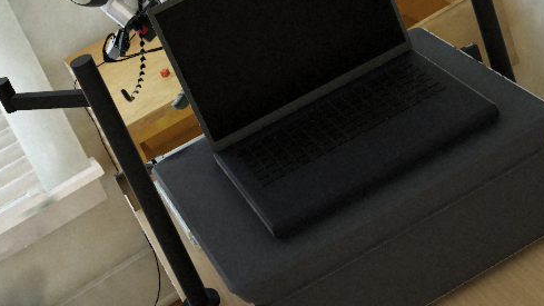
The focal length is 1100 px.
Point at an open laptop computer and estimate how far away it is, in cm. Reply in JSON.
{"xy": [298, 114], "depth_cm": 164.0}
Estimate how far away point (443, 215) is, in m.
1.439
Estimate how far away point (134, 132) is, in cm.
218.9
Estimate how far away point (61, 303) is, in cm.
277.2
